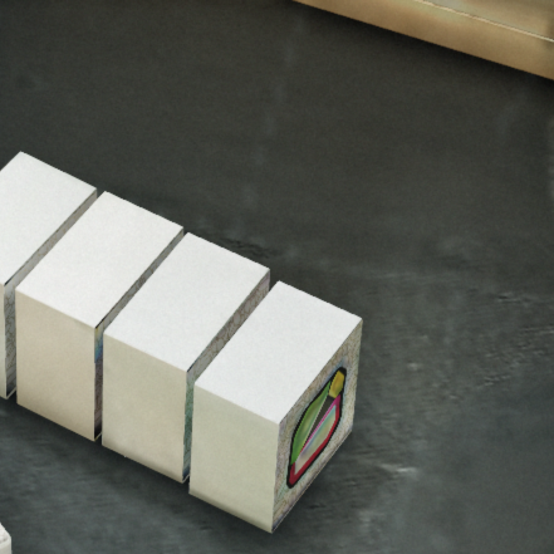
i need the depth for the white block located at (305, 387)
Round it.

69 cm

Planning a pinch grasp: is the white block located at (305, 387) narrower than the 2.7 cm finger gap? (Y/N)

N

